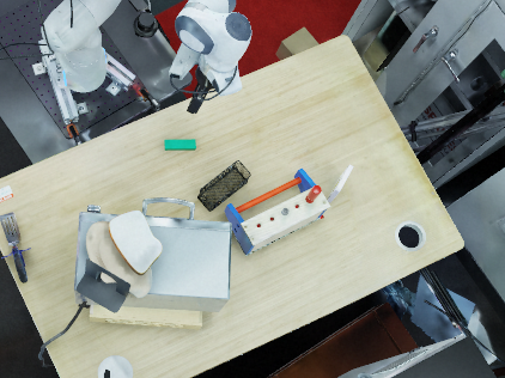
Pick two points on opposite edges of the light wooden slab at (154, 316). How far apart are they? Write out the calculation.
Physical span ≈ 29.9 cm
Opposite edges: (89, 312), (202, 320)
Span in pixels = √((202 - 89)² + (320 - 312)²) = 113 px
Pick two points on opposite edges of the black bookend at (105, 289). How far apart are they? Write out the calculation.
Physical span ≈ 11.7 cm
Opposite edges: (83, 276), (125, 300)
Span in pixels = √((125 - 83)² + (300 - 276)²) = 48 px
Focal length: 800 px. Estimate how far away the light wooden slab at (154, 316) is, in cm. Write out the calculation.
Distance from the camera = focal length × physical span / span in pixels = 800 × 29.9 / 113 = 211.7 cm
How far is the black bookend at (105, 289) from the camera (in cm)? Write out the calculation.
Distance from the camera = focal length × physical span / span in pixels = 800 × 11.7 / 48 = 195.0 cm
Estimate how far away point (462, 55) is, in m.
2.738
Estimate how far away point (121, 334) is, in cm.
218.6
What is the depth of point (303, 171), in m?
2.247
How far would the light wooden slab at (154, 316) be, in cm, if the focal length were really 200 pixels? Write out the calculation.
Distance from the camera = focal length × physical span / span in pixels = 200 × 29.9 / 113 = 52.9 cm
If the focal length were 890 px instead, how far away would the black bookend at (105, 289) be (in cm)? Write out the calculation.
Distance from the camera = focal length × physical span / span in pixels = 890 × 11.7 / 48 = 216.9 cm
